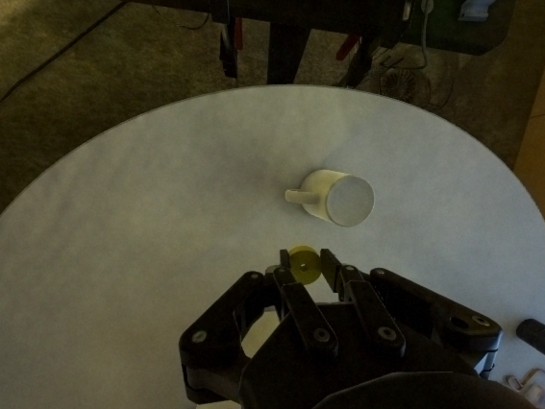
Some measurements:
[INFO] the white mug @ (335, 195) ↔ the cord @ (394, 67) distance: 32.4 cm
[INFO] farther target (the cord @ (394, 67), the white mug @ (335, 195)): the cord
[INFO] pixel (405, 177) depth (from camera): 31.9 cm
